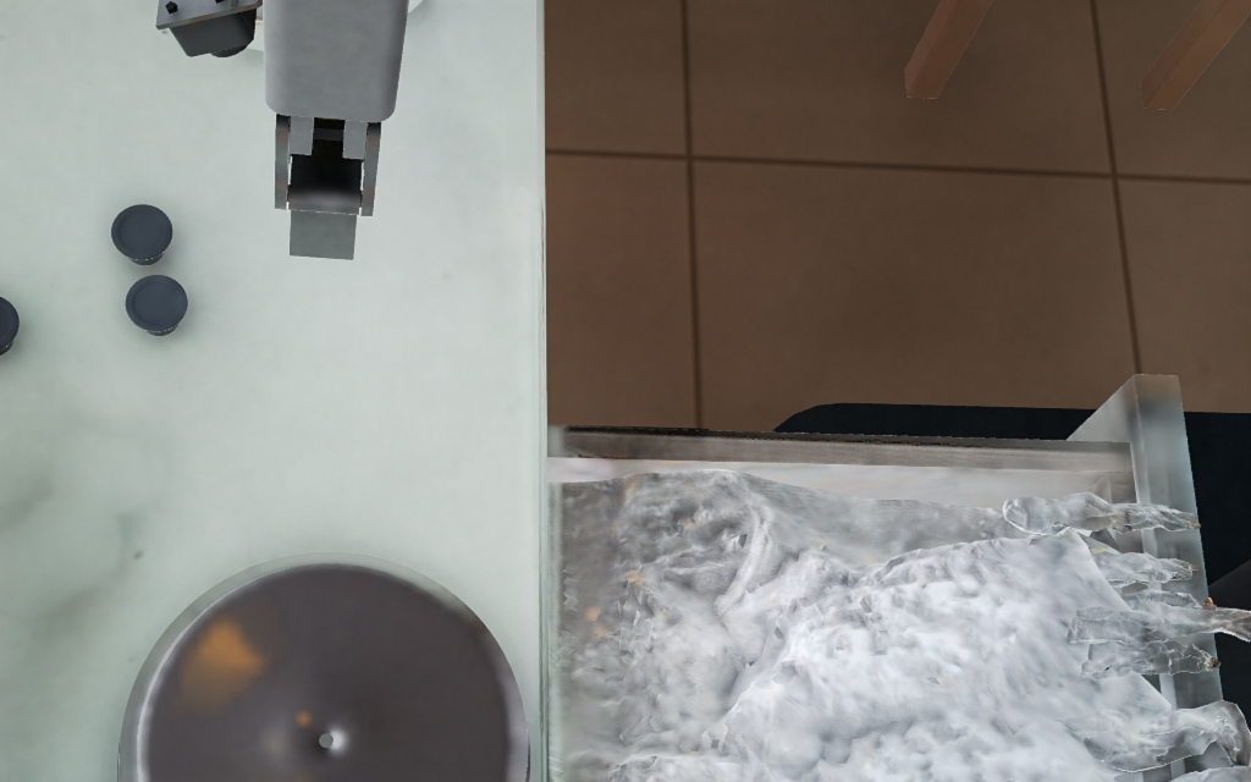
I'm about to grab the black knob located at (150,241). How wide is it? Reply in plain English.
Close to 2.5 cm.
From this vantage point, how far off is the black knob located at (150,241)? Reply in plain English.
Looks like 80.0 cm.
